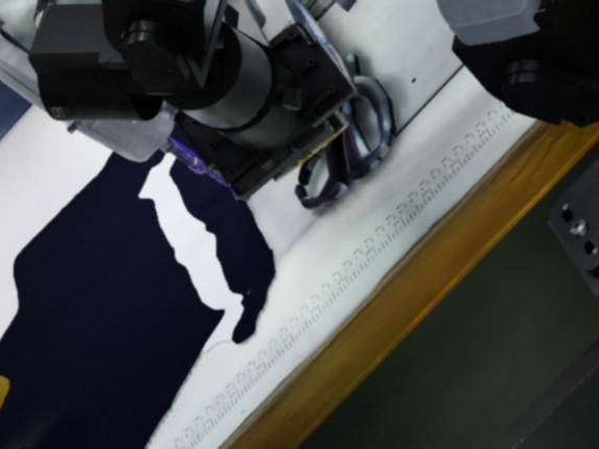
Query: Estimate the true distance between pixel <28, 396> and pixel <367, 21>.
A: 136 cm B: 71 cm C: 38 cm D: 20 cm
Result: C
Query: I need to know: is pixel <28, 396> nearer the camera than pixel <407, 262> is?
A: No B: Yes
Result: A
Query: Roughly how far is pixel <282, 339> from pixel <407, 262> in the actual scene?
A: 11 cm B: 16 cm
Result: A
